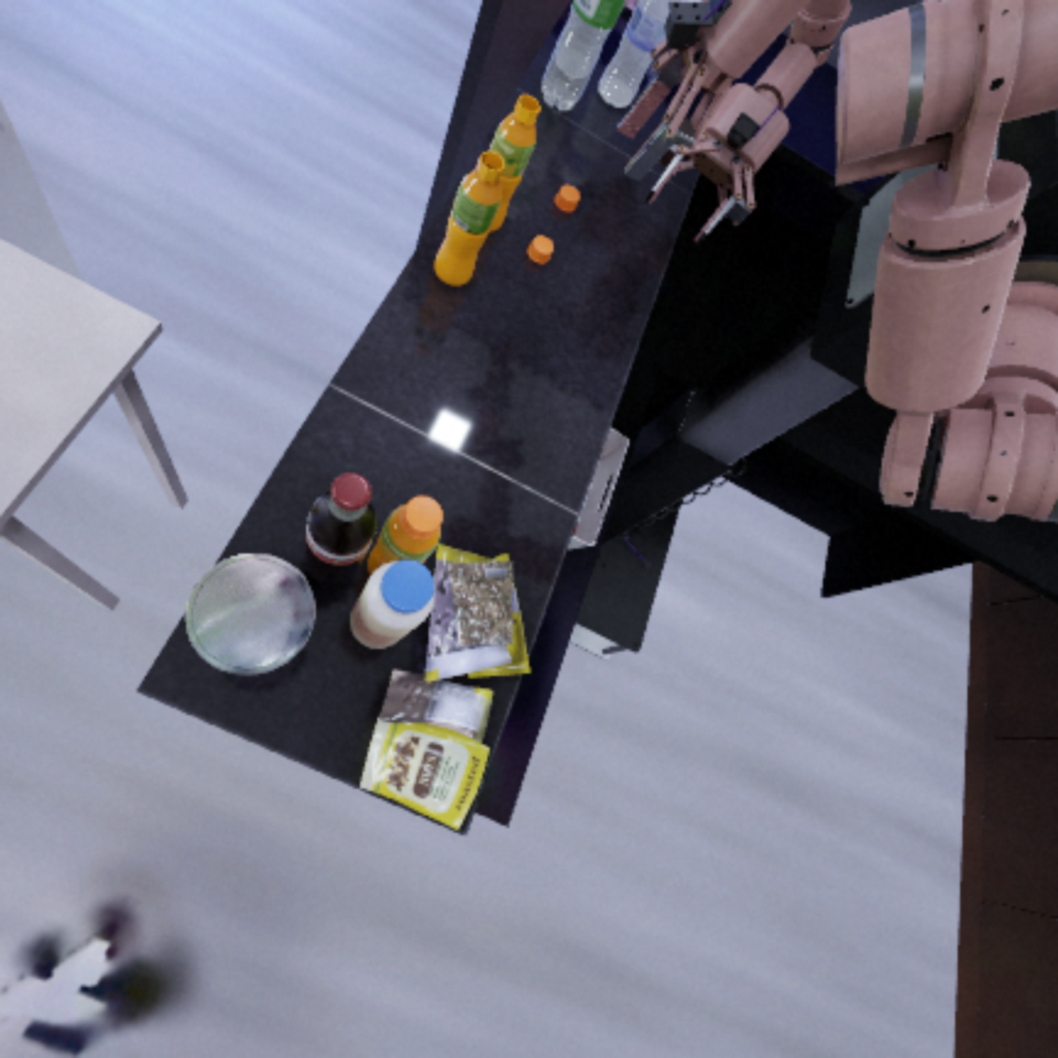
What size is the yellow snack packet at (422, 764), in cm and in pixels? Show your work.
Actual size: about 11.0 cm
Endpoints: (370, 742), (477, 789)
Size in pixels = sqrt((477 - 370)^2 + (789 - 742)^2) = 117 px
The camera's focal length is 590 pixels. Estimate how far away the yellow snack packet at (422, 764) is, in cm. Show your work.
Distance from the camera = focal length * actual size / size in pixels = 590 * 11.0 / 117 = 55.5 cm
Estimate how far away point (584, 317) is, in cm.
78.5
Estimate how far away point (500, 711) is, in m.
0.590
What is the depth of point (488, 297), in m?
0.750
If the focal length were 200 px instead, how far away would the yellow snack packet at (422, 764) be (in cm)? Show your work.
Distance from the camera = focal length * actual size / size in pixels = 200 * 11.0 / 117 = 18.8 cm
